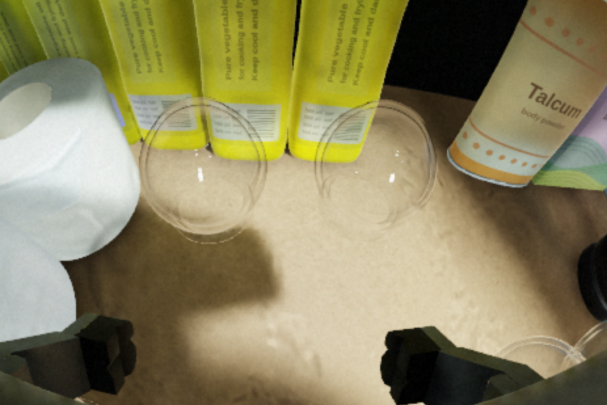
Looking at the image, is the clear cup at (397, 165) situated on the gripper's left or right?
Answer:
Right.
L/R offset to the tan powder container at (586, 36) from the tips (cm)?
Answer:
20.4 centimeters right.
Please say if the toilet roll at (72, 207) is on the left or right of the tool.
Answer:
Left.
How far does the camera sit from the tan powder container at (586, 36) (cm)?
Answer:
Approx. 10.9 centimeters.
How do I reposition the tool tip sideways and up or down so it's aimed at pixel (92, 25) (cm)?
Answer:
10.6 centimeters left / 14.5 centimeters up.
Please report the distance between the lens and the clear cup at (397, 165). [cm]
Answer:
Approx. 14.6 centimeters.
